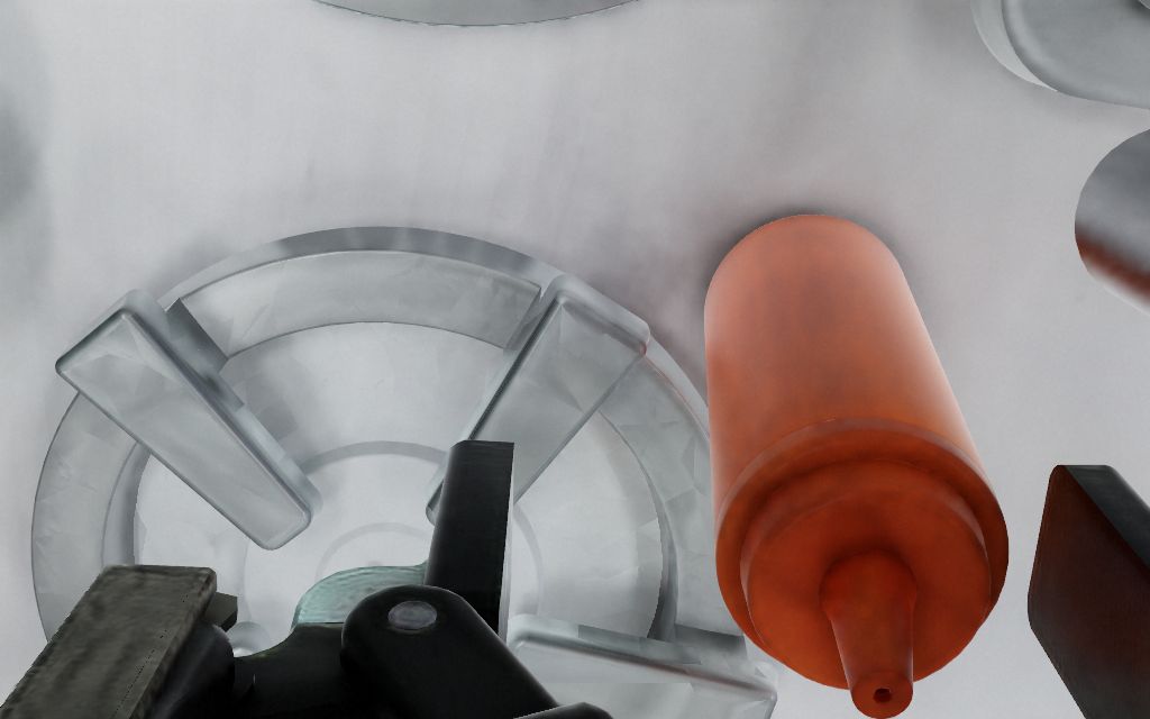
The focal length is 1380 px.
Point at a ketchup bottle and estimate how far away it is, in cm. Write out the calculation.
Location: (784, 301)
Endpoints: (707, 383), (932, 346)
Size in the image = sqrt((932 - 707)^2 + (383 - 346)^2) = 228 px
True size ≈ 3.2 cm
Distance = focal length * true size / size in the image = 1380 * 3.2 / 228 = 19.4 cm
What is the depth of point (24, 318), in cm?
24.8
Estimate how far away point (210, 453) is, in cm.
22.9
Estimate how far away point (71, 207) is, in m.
0.240
